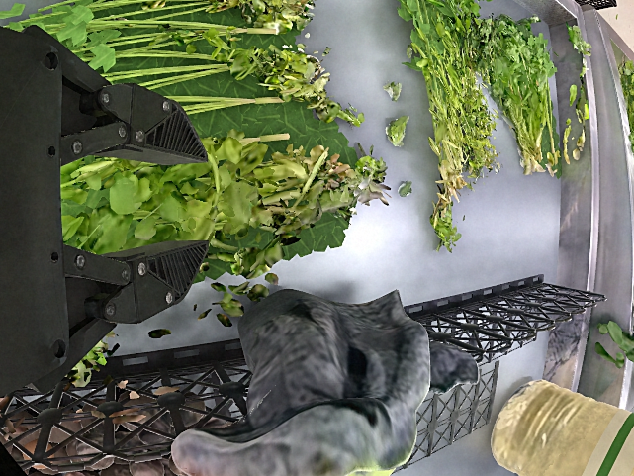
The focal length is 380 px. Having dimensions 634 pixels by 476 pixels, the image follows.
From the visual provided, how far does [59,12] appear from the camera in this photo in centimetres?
20.1

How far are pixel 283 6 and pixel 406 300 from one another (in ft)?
1.013

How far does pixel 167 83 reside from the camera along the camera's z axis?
25.6cm

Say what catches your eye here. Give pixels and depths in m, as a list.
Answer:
- dark grey cloth (356, 373): 0.222 m
- black plastic lattice divider (497, 295): 0.464 m

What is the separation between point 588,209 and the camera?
492 mm

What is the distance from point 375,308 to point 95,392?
23.6 centimetres

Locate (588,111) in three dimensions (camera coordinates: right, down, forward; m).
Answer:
(0.425, -0.211, 0.470)

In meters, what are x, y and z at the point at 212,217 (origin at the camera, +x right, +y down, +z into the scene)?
(-0.062, -0.013, 0.219)

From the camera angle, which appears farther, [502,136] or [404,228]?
[502,136]

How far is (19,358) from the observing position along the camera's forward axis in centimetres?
6.0

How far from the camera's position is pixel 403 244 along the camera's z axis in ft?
1.250

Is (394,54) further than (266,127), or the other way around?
(394,54)

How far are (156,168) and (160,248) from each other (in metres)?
0.075

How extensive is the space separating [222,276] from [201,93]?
0.481 ft

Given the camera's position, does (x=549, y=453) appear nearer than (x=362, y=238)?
No

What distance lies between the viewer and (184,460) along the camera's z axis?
14.7 cm

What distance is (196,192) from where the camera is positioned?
0.211 m

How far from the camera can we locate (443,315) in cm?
40.1
